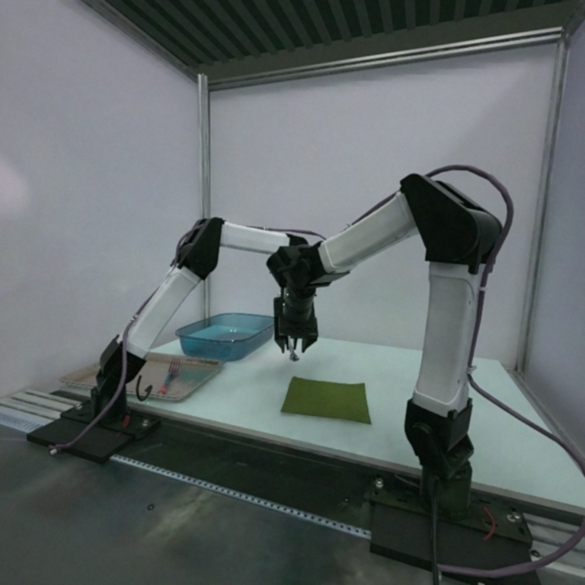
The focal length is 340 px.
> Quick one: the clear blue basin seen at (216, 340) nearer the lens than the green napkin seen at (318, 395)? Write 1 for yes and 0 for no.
0
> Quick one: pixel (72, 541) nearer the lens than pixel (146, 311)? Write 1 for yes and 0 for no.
1
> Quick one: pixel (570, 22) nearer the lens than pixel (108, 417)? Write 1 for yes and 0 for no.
0
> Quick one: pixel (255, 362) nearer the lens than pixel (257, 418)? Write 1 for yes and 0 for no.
0
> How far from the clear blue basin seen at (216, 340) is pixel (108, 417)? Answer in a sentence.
It's about 38.5 centimeters.
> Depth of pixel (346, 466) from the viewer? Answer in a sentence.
That's 59.4 centimeters.
